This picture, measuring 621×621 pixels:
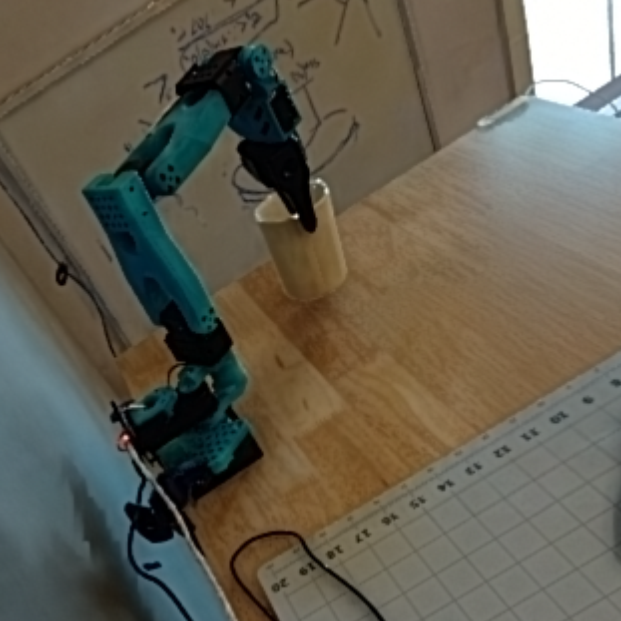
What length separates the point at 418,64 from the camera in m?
1.676

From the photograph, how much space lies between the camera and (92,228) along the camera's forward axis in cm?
148.1

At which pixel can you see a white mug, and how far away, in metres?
(316,278), 0.753 metres

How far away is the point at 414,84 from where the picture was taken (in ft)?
5.560

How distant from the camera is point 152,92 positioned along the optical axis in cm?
145.3

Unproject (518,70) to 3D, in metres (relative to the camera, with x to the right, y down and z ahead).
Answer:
(0.451, -0.504, 1.817)

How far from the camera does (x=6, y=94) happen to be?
1.344 metres

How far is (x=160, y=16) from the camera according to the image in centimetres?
141.8

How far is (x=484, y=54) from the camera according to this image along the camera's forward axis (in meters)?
1.778

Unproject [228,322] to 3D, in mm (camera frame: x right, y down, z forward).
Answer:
(-104, 23, 834)

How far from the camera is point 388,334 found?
712mm
